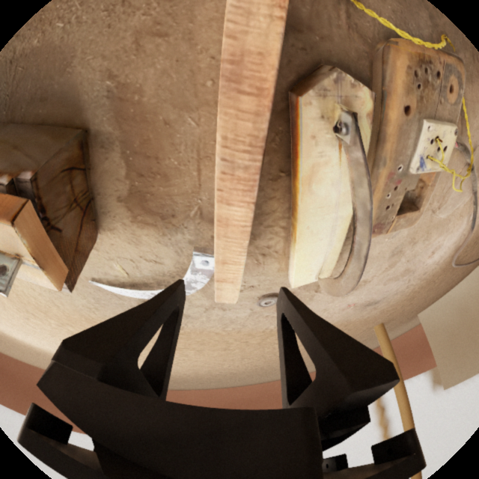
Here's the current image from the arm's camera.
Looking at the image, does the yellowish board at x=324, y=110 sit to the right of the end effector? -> Yes
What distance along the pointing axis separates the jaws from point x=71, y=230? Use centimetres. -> About 6.9 centimetres
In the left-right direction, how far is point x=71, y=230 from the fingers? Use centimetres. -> 17.9 centimetres to the left
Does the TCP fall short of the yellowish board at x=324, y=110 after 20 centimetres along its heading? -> No
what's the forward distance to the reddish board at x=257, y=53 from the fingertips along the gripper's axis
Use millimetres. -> About 15 millimetres
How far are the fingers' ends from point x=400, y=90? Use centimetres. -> About 22.4 centimetres
